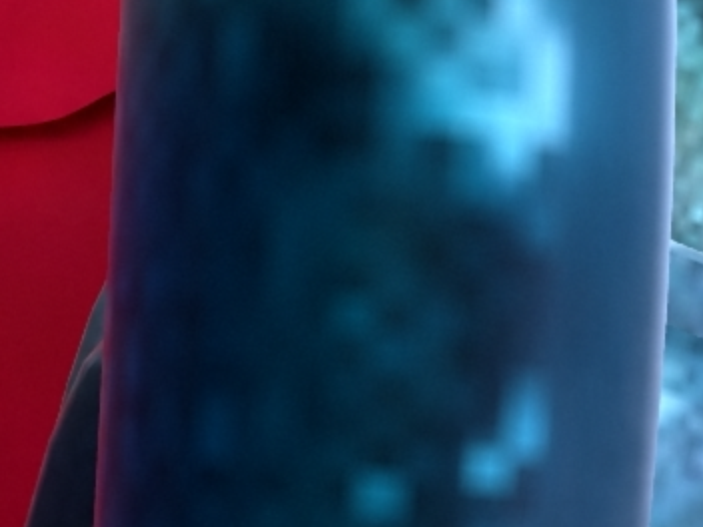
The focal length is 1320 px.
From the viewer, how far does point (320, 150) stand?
60mm

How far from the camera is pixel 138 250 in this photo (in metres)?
0.066

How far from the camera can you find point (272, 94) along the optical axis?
0.061 m

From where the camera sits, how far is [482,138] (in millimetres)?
59

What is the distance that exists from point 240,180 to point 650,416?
0.023 metres

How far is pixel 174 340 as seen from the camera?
0.062 metres

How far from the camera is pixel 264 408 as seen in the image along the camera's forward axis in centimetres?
5.9

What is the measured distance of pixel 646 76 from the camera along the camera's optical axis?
0.208 ft

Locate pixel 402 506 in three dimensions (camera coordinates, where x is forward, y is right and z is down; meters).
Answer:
(0.056, 0.002, 0.011)

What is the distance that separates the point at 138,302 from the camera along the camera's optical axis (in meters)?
0.065

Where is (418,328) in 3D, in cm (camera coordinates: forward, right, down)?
(5.7, 0.3, 0.3)

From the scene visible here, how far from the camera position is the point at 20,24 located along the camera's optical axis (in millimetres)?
212

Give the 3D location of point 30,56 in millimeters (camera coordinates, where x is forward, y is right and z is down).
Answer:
(212, -50, -32)
